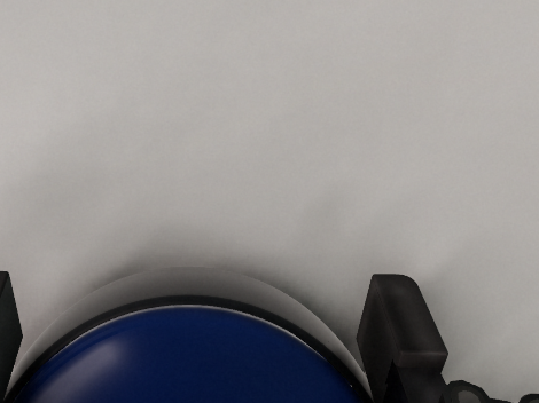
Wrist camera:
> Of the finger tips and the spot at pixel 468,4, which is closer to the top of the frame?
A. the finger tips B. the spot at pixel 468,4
B. the spot at pixel 468,4
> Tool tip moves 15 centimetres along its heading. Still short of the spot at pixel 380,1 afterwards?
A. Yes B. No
B. No
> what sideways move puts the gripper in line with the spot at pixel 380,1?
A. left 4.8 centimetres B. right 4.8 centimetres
B. right 4.8 centimetres
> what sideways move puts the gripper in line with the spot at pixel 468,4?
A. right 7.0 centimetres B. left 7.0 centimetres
A. right 7.0 centimetres
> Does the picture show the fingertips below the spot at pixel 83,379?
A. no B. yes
A. no
